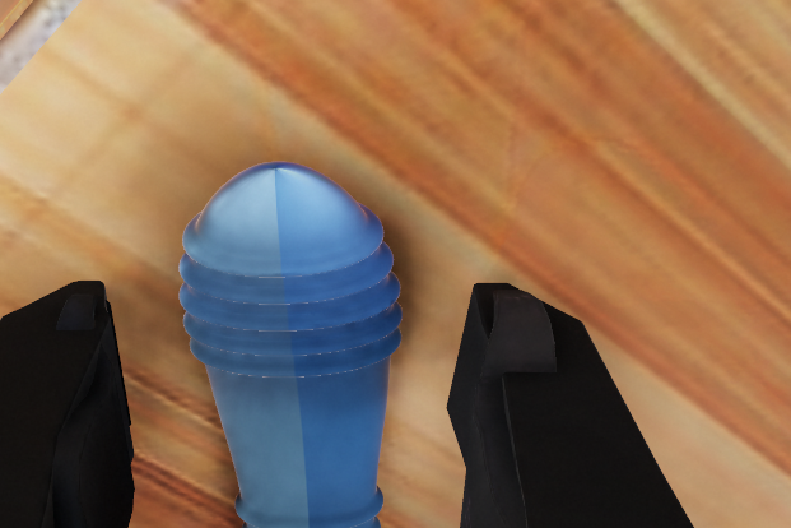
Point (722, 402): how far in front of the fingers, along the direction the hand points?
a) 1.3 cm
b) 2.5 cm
a
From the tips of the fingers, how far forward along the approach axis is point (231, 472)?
1.3 cm.
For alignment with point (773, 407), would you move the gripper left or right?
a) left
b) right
b
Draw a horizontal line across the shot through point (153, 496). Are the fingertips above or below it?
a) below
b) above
b
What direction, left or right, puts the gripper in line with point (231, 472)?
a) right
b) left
b
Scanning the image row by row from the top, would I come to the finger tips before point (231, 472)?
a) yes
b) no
a
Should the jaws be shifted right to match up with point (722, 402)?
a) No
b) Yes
b
